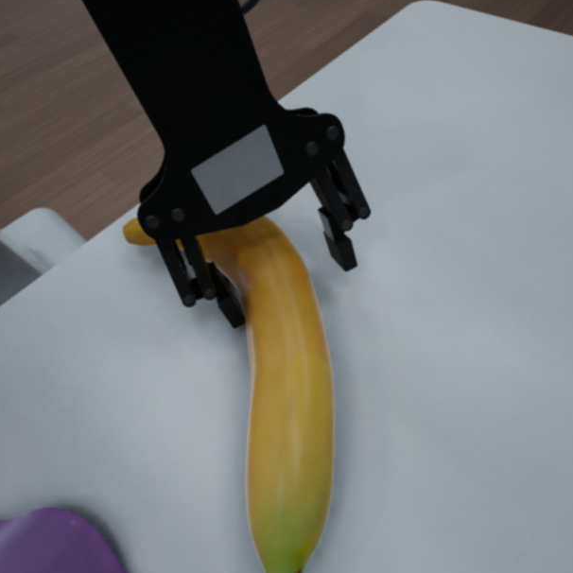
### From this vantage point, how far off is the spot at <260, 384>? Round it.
14 cm

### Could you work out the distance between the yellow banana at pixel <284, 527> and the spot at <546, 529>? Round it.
11 cm

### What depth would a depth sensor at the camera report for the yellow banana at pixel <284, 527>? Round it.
12 cm

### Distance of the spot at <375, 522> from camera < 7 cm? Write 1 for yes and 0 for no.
0

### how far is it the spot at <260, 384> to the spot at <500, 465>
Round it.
11 cm

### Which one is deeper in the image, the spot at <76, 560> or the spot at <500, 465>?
the spot at <500, 465>

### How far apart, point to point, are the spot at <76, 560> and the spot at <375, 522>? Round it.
12 cm

